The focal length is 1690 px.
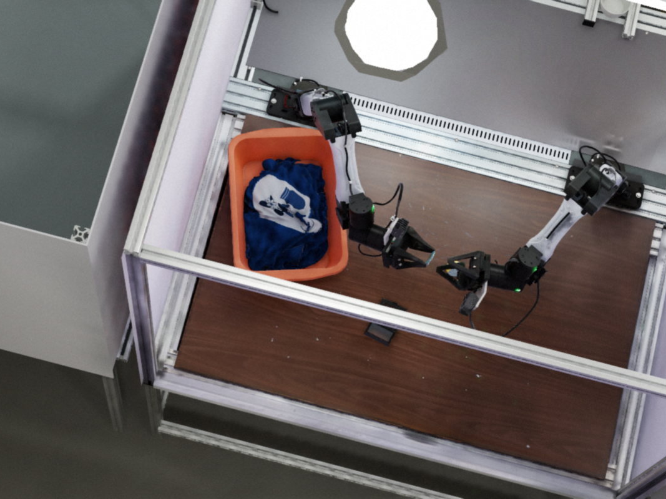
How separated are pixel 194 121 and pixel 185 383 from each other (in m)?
0.705

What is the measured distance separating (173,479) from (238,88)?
1.185m

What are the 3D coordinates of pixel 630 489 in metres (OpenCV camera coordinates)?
(0.711, 0.574, 4.049)

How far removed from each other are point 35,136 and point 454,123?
42.78 inches

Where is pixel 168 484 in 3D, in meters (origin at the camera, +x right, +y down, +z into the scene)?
(-0.471, 0.675, 4.852)

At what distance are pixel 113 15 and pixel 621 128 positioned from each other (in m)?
1.372

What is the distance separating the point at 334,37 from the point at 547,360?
1540 mm

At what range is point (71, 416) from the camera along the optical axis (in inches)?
192.52

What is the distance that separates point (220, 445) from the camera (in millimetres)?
4719

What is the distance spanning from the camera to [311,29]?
448.6cm

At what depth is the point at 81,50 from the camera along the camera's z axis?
174.09 inches

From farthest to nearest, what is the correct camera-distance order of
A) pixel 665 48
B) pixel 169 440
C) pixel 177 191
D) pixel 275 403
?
pixel 169 440 > pixel 665 48 > pixel 275 403 > pixel 177 191

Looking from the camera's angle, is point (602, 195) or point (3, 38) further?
point (3, 38)

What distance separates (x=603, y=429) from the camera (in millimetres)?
4217

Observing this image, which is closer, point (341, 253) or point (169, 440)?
point (341, 253)

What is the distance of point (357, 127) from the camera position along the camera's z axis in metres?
3.974

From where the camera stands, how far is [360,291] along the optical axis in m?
4.278

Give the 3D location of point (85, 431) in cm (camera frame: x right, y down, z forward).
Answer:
(-71.3, 52.5, 488.1)

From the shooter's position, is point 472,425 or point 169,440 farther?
point 169,440

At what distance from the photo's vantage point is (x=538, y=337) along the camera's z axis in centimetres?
427.7

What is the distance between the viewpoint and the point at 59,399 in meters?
4.903

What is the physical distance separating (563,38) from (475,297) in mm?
913

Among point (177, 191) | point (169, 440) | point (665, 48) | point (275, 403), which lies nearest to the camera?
point (177, 191)
